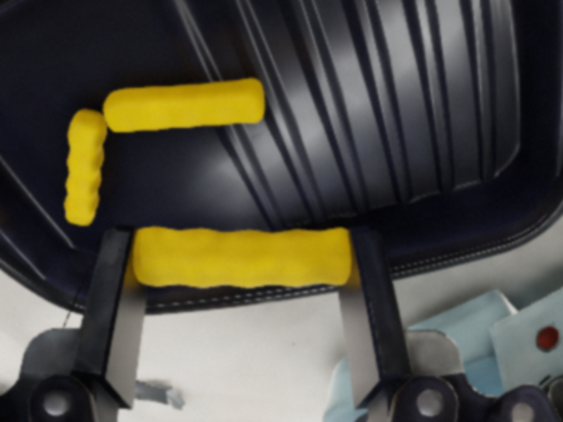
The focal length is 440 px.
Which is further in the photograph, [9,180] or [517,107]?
[9,180]

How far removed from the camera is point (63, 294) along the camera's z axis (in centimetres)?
18.7

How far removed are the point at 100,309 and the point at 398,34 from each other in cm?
10.9

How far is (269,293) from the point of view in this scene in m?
0.169

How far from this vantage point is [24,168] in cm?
16.5

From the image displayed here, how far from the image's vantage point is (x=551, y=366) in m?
0.160

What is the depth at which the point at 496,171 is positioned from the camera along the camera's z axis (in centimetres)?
16.0

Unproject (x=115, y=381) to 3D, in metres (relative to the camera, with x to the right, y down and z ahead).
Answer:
(-0.031, 0.034, 0.078)

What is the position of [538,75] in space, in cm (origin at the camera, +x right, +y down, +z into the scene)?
(8.2, -3.9, 11.8)

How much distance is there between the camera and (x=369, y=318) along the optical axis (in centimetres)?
8.5

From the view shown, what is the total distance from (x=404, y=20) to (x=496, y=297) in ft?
0.511

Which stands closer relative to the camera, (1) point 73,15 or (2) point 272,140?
(1) point 73,15

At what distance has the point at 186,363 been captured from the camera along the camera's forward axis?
295mm

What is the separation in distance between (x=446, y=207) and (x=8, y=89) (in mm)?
173

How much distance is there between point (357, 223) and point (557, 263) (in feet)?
0.429

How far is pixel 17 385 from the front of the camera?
0.231ft

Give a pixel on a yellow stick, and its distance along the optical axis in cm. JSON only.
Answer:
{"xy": [326, 251], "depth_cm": 9.9}

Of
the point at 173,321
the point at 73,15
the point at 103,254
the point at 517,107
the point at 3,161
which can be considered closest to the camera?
the point at 103,254
